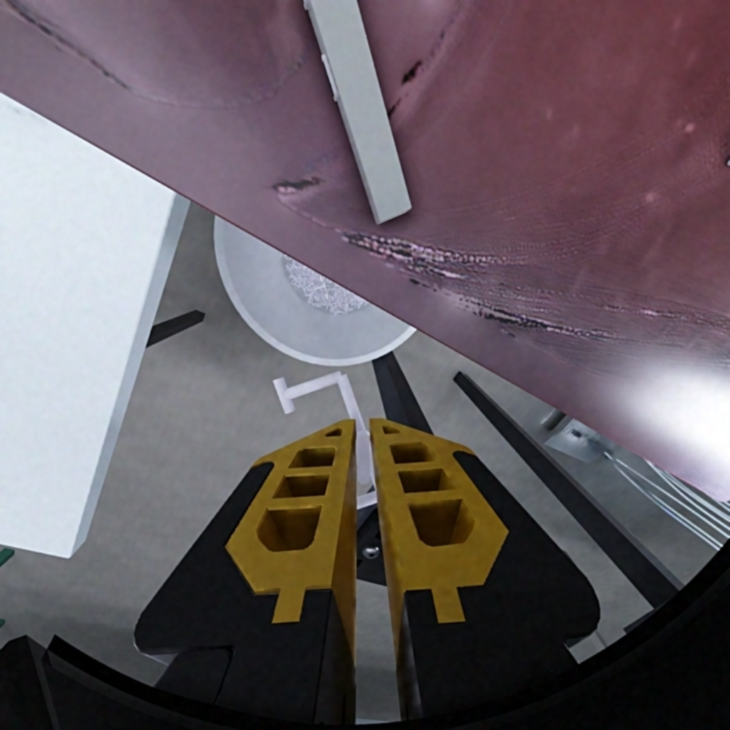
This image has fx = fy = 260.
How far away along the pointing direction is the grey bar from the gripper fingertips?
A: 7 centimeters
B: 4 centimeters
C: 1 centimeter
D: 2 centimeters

A

